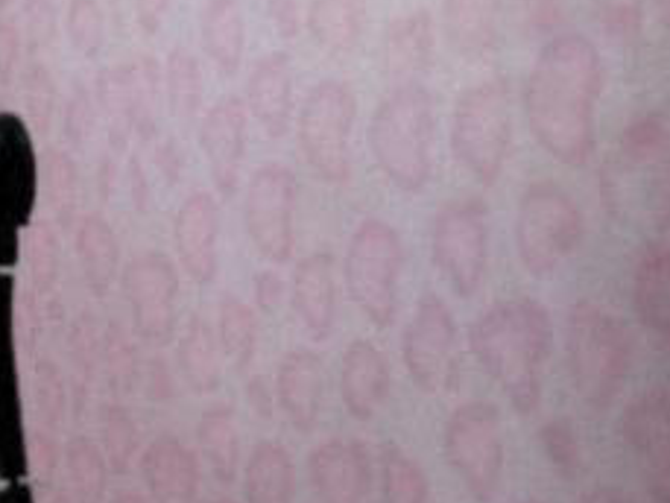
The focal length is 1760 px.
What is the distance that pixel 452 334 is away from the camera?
1119 mm

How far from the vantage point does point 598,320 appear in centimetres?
100.4

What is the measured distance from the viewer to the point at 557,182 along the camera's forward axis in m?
1.022

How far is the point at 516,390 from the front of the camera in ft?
3.511

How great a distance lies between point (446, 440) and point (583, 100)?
255 mm

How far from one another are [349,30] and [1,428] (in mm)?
398

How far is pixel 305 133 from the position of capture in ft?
4.055

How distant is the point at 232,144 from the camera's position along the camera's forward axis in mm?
1317

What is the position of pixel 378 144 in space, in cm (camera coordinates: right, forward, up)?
(2.8, 116.5, 7.0)

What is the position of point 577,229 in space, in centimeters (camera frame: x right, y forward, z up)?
(13.7, 101.1, 1.2)

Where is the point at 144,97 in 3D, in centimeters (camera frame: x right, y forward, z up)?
(-15.4, 141.9, 12.4)

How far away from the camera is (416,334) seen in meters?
1.150

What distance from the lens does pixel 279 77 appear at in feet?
4.122

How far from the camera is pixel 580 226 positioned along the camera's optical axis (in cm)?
100.9
